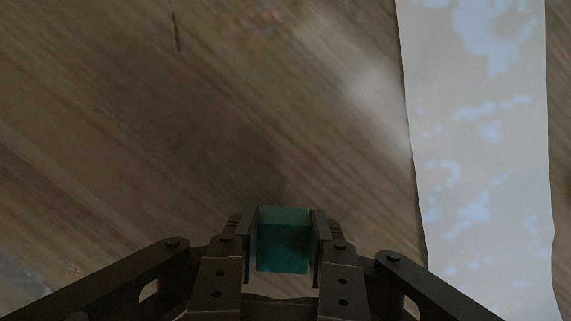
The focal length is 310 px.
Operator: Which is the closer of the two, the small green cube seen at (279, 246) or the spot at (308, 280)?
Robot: small green cube seen at (279, 246)
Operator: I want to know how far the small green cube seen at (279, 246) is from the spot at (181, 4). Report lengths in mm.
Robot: 142
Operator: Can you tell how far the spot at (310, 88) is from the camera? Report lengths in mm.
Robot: 179
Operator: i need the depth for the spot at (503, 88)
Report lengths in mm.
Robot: 175
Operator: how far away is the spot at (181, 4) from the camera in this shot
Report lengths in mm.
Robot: 170
